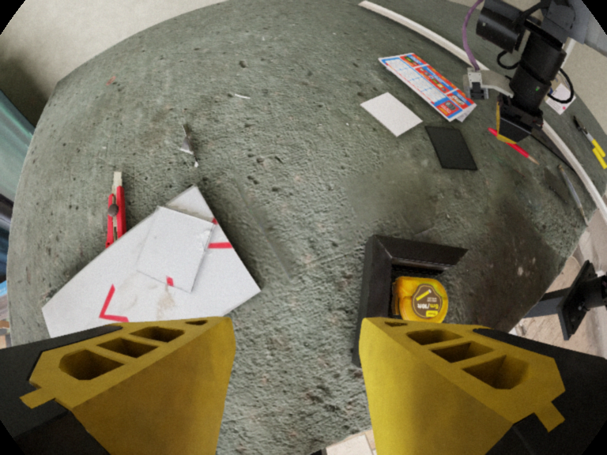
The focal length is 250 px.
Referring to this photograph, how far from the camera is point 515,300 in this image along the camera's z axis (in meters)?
0.278

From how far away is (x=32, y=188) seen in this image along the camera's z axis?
0.339 metres

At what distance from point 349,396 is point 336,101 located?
0.453m

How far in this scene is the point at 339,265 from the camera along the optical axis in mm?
298

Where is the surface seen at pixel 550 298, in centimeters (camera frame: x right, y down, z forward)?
(57.1, 16.4, 35.1)

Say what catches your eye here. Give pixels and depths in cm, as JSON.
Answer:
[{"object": "white rail", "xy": [449, 47], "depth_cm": 50.1}, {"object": "large white board", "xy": [88, 302], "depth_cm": 25.2}, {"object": "small square panel", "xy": [168, 242], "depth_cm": 28.5}, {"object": "printed paper flyer", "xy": [419, 72], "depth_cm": 44.4}]

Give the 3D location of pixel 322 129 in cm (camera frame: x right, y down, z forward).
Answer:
(3.0, -15.6, 37.4)

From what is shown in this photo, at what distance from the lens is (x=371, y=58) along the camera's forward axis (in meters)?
0.465

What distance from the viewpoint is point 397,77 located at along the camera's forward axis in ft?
1.444

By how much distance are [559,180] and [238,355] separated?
0.754 meters

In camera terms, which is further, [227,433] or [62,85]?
[62,85]

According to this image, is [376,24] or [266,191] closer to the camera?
[266,191]

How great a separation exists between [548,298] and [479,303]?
0.337m

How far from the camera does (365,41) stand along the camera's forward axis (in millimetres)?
498

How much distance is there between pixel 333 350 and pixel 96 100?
772mm

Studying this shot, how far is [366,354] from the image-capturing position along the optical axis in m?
0.067

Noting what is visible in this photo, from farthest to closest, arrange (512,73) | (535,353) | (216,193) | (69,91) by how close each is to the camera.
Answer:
(512,73) > (69,91) > (216,193) > (535,353)

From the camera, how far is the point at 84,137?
383mm
